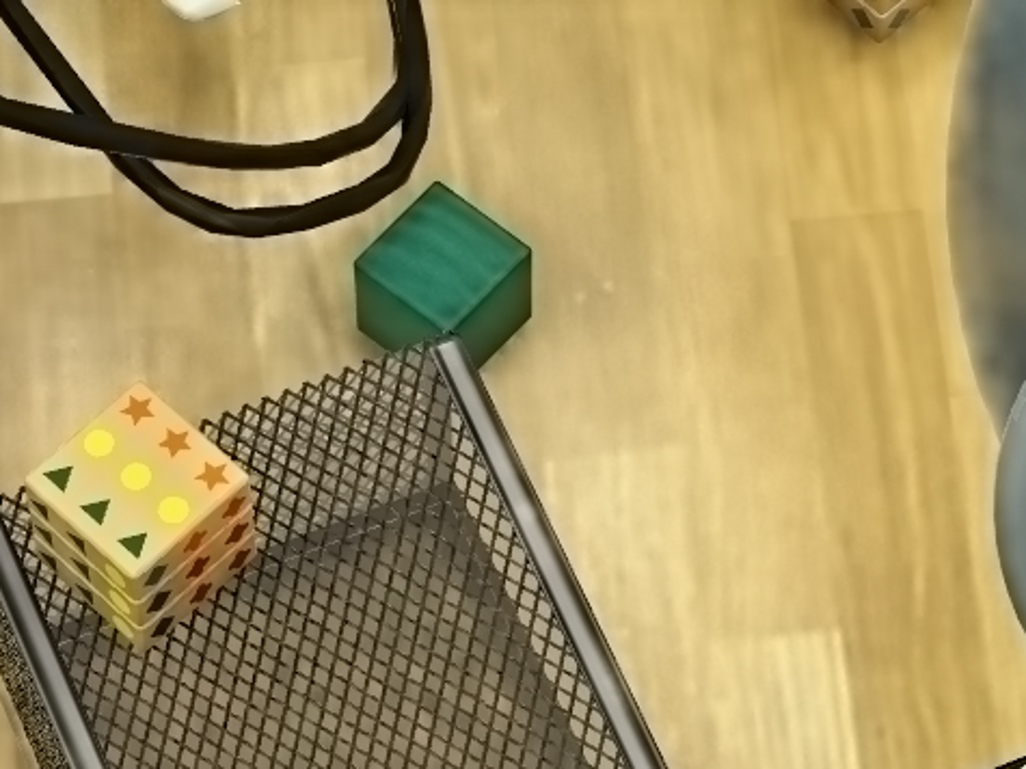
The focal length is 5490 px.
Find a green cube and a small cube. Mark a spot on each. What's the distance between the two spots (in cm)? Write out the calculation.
Green cube: pixel (487, 288), depth ≈ 107.0 cm
Small cube: pixel (147, 528), depth ≈ 98.0 cm
Difference in the image plane ≈ 8.7 cm
Depth difference = 107.0 - 98.0 = 9.0 cm
Total distance = √(difference in the image plane² + depth difference²) = √(8.7² + 9.0²) = 12.5 cm
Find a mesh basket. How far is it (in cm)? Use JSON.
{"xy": [279, 748], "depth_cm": 99.6}
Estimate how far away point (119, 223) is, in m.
1.111
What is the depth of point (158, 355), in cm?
109.9
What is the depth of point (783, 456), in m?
1.080
